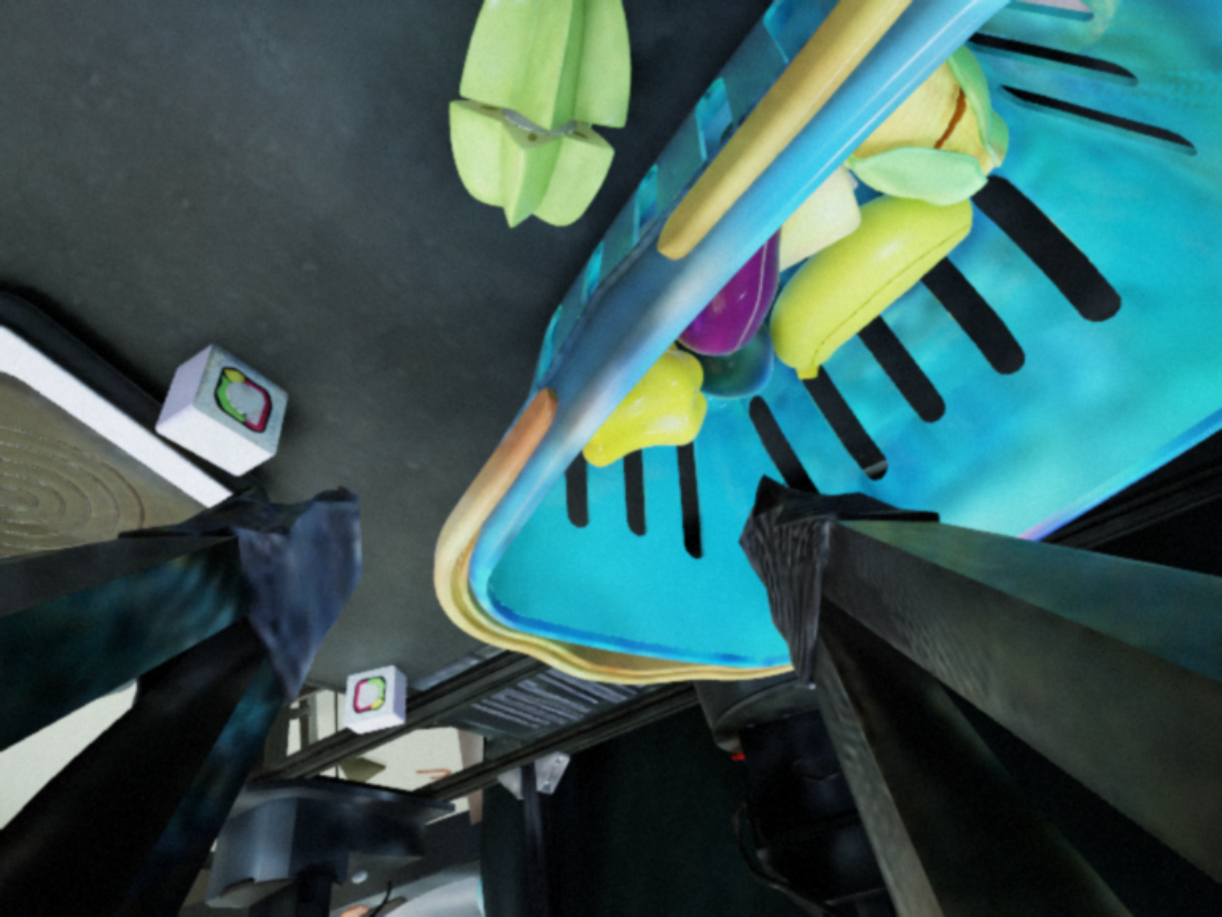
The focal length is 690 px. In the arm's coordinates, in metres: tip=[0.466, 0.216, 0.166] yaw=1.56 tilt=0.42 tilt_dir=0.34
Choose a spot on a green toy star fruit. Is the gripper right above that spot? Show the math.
Green toy star fruit: pixel (587, 51)
Spot straight below the gripper: (504, 97)
Error right in the image ≈ 0.025 m
Error up in the image ≈ 0.012 m
Image right, in the arm's axes = (cos(yaw), sin(yaw)) = (cos(1.56), sin(1.56)) = (0.011, 1.000)
Image up, in the arm's axes = (-sin(yaw), cos(yaw)) = (-1.000, 0.011)
Move = error right · image right + error up · image up = 0.025 · (0.011, 1.000) + 0.012 · (-1.000, 0.011) = (-0.012, 0.025) m
Target = tip + move = (0.466, 0.216) + (-0.012, 0.025) = (0.454, 0.241) m
Distance to move = √((-0.012)² + 0.025²) = 0.028 m
Lined up (within 0.02 m)? 0.028 ≥ 0.02, so no
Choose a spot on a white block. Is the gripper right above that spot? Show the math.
White block: pixel (212, 416)
Spot straight below the gripper: (504, 97)
Error right in the image ≈ -0.124 m
Error up in the image ≈ -0.102 m
Image right, in the arm's axes = (cos(yaw), sin(yaw)) = (cos(1.56), sin(1.56)) = (0.011, 1.000)
Image up, in the arm's axes = (-sin(yaw), cos(yaw)) = (-1.000, 0.011)
Move = error right · image right + error up · image up = -0.124 · (0.011, 1.000) + (-0.102) · (-1.000, 0.011) = (0.101, -0.125) m
Target = tip + move = (0.466, 0.216) + (0.101, -0.125) = (0.567, 0.091) m
Distance to move = √(0.101² + (-0.125)²) = 0.161 m
Lined up (within 0.02 m)? 0.161 ≥ 0.02, so no
